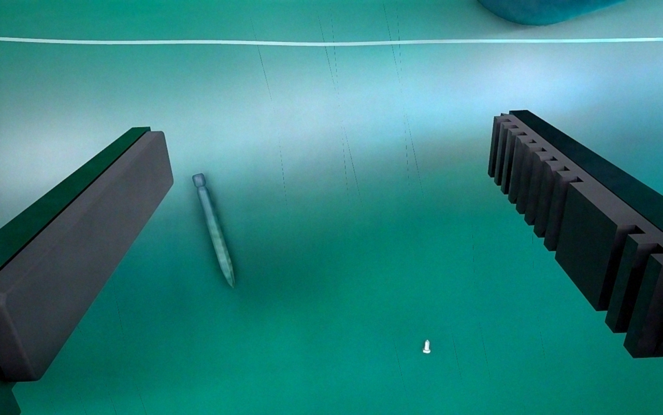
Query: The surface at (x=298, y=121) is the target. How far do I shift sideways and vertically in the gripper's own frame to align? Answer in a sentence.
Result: Shift 11 millimeters to the left and 22 millimeters down.
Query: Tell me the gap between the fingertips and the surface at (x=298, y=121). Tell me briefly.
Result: Approximately 96 millimeters.
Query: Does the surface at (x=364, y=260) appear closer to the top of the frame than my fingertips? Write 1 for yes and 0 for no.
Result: 0.
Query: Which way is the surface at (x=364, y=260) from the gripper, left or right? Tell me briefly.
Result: Right, no doubt.
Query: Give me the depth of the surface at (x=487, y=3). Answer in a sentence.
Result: The depth is 179 millimeters.
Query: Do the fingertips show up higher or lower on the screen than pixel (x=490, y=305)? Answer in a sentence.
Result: The fingertips are higher in the frame.
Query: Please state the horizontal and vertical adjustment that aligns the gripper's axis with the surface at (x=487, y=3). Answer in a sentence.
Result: To line the gripper up with the surface at (x=487, y=3) in its own frame, it should move 59 millimeters to the right and 21 millimeters up.
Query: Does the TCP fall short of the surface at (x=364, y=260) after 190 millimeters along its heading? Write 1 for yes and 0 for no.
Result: 0
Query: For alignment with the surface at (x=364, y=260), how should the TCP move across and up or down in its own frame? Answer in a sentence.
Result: To line the gripper up with the surface at (x=364, y=260) in its own frame, it should move 15 millimeters to the right and 76 millimeters down.
